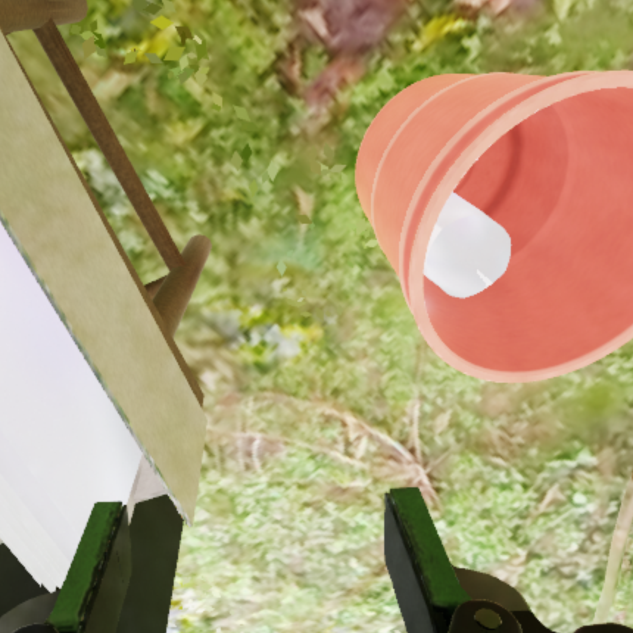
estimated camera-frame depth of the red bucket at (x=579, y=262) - 64.7 cm
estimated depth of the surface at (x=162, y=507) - 57.8 cm
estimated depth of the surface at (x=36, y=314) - 21.9 cm
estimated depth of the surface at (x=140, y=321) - 30.3 cm
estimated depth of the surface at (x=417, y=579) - 11.8 cm
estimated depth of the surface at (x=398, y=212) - 53.6 cm
